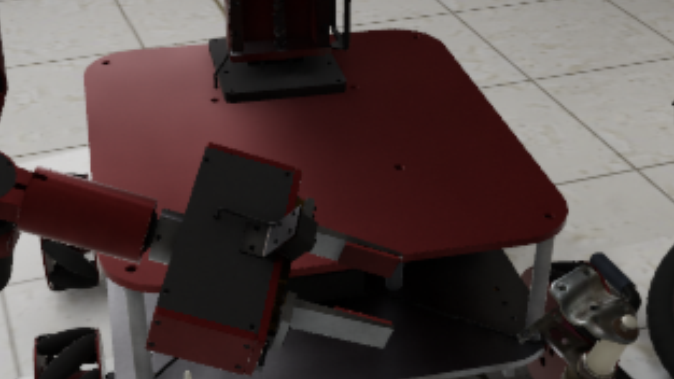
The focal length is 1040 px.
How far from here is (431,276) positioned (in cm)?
139.4

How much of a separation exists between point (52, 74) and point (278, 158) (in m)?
1.14

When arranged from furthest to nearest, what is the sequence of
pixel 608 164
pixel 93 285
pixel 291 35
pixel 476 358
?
pixel 608 164 > pixel 93 285 > pixel 291 35 > pixel 476 358

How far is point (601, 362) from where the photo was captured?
2.766 feet

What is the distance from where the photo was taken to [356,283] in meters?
1.35

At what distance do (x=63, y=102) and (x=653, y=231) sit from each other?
47.09 inches

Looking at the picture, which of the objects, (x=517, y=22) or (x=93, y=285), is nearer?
(x=93, y=285)

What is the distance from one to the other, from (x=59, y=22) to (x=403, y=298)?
1.49 m

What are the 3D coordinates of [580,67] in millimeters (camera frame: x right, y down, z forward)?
(544, -272, 2330)

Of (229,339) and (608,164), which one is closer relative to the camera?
(229,339)

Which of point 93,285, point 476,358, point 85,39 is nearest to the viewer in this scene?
point 476,358

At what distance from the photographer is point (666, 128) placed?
208.9 centimetres

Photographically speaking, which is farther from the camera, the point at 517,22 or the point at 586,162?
the point at 517,22

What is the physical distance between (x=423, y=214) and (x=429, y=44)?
0.48m

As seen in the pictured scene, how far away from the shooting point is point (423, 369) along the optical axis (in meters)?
1.24

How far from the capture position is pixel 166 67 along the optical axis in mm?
1521

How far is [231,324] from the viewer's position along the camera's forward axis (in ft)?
2.20

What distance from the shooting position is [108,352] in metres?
1.50

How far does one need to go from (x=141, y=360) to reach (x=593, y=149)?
45.16 inches

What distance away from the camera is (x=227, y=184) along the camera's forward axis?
2.453 feet

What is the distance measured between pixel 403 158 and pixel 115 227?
0.65 metres

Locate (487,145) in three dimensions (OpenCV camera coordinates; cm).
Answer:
(19.2, -5.6, 133.1)

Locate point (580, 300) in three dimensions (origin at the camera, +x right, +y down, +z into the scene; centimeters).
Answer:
(19.9, 9.1, 84.7)
